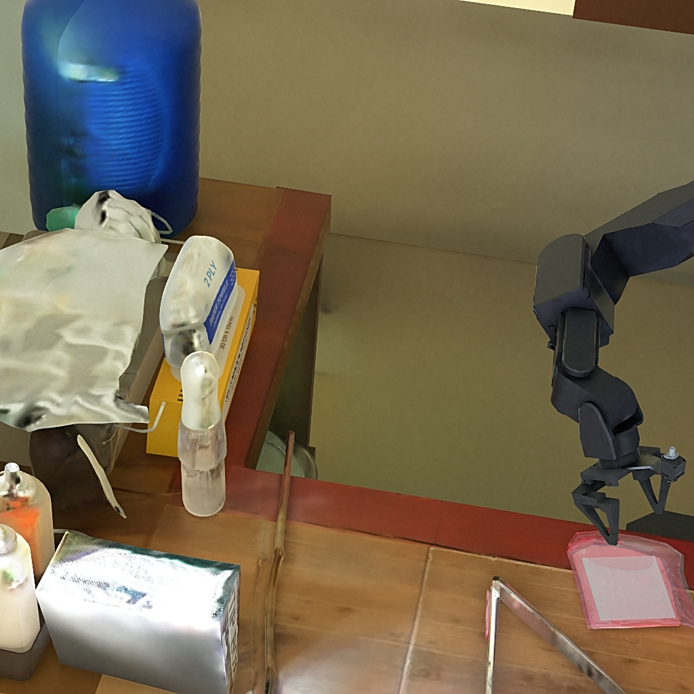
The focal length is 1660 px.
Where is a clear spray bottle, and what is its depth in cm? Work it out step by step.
Pixel: (207, 419)
Endpoints: (178, 433), (225, 433)
Size in the image = 225 - 178 = 47 px
Actual size ≈ 6.8 cm
Depth = focal length × actual size / size in the image = 1660 × 6.8 / 47 = 240.2 cm
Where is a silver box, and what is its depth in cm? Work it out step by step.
Pixel: (109, 587)
Endpoints: (36, 596), (238, 634)
Size in the image = √((238 - 36)² + (634 - 596)²) = 206 px
Actual size ≈ 26.7 cm
Depth = focal length × actual size / size in the image = 1660 × 26.7 / 206 = 215.2 cm
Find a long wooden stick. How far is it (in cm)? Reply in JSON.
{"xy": [284, 495], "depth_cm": 249.1}
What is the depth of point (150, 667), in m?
2.165
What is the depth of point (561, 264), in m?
2.401
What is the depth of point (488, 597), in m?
2.344
